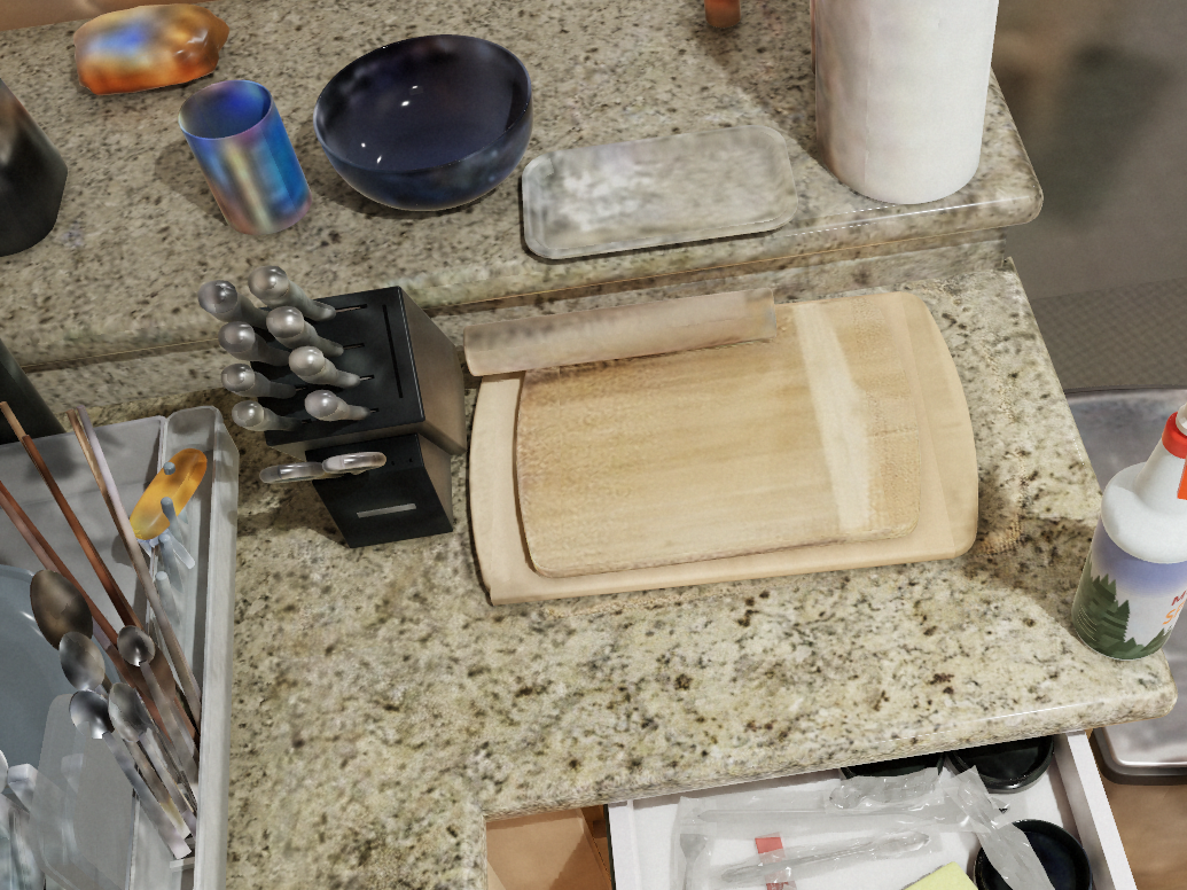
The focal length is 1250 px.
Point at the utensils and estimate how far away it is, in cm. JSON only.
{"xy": [55, 607], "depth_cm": 84.8}
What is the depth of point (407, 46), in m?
1.227
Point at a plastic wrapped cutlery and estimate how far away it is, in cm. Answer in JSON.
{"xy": [992, 832], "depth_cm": 104.6}
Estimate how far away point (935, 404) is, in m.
1.158
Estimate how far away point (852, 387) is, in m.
1.151
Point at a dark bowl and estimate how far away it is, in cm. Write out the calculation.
Position in the image: (445, 91)
Endpoints: (316, 135), (533, 111)
Apparent span = √((533 - 316)² + (135 - 111)²) = 218 px
True span ≈ 20.7 cm
Distance from the camera = focal length × true span / apparent span = 1250 × 20.7 / 218 = 118.7 cm
